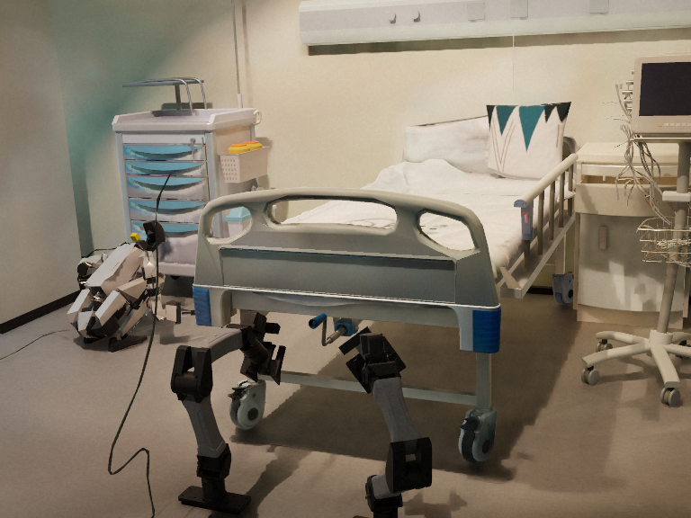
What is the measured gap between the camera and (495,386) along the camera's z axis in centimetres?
300.9

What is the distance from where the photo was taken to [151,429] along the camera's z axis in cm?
277.0

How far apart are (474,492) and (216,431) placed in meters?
0.731

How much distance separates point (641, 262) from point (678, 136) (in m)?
0.771

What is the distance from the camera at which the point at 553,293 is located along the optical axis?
3.907 metres

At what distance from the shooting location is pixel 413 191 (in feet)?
10.936

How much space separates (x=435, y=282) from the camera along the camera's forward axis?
7.231 feet

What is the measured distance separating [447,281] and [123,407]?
1.393 metres

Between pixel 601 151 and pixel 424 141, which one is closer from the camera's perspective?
pixel 601 151

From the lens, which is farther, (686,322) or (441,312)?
(686,322)

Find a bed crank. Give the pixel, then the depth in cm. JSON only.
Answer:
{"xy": [339, 332], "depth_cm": 235.6}

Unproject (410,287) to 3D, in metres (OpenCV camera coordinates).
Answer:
(0.176, 0.077, 2.234)

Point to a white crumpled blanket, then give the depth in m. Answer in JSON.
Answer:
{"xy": [427, 173], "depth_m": 3.653}

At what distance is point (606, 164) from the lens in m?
3.461

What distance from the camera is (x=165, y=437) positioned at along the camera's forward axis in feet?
8.878

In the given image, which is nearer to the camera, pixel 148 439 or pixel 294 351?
pixel 148 439

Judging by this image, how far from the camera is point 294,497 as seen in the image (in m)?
2.301

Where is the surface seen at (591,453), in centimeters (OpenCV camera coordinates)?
(73.8, 58.4, 248.1)

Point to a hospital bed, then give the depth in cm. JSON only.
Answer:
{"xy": [345, 265], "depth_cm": 229.2}

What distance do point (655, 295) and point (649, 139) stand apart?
0.887m
